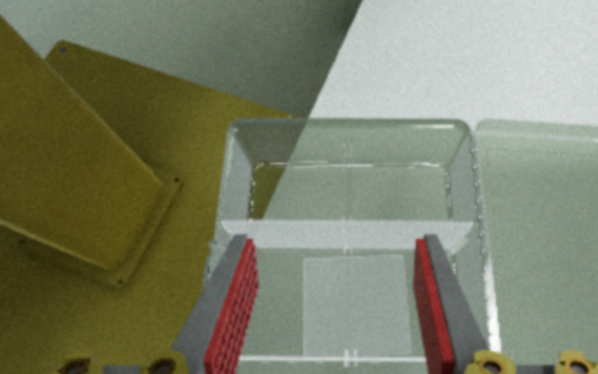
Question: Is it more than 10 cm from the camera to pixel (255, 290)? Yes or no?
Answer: Yes.

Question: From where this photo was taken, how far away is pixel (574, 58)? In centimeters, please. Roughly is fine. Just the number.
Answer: 29

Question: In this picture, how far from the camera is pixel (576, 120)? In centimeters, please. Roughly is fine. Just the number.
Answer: 28

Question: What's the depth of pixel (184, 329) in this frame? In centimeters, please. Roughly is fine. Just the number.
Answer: 14

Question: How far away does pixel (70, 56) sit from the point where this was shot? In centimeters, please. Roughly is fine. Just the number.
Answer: 90

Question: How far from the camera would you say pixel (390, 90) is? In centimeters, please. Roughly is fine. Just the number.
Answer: 30

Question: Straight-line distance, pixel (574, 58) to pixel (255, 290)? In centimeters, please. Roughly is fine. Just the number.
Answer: 25

